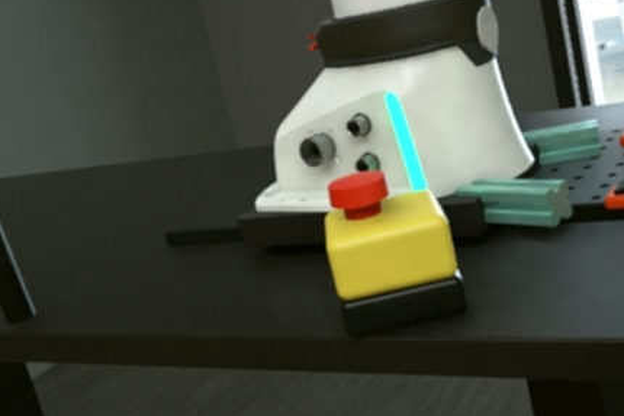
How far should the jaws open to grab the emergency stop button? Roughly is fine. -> Around 0.07 metres.
